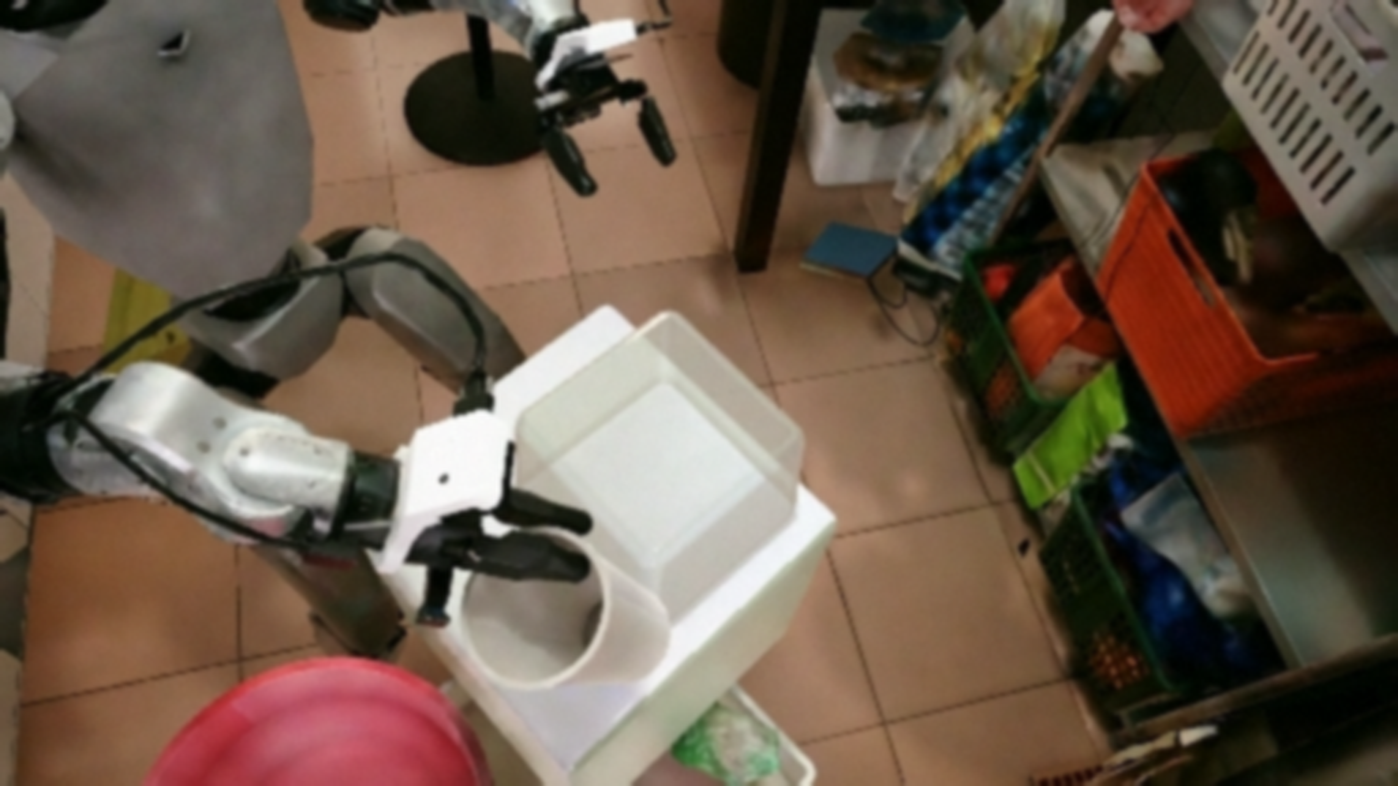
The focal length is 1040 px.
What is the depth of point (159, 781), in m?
0.831
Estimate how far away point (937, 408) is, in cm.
182.6
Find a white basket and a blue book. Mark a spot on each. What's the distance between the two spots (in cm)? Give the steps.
White basket: at (1344, 216), depth ≈ 91.5 cm
Blue book: at (839, 255), depth ≈ 195.1 cm
Offset in the image plane ≈ 32.2 cm
Depth offset = 195.1 - 91.5 = 103.6 cm
Total distance = √(offset in the image plane² + depth offset²) = √(32.2² + 103.6²) = 108.5 cm
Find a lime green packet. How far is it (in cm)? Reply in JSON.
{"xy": [1063, 451], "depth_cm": 154.8}
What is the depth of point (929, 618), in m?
1.624
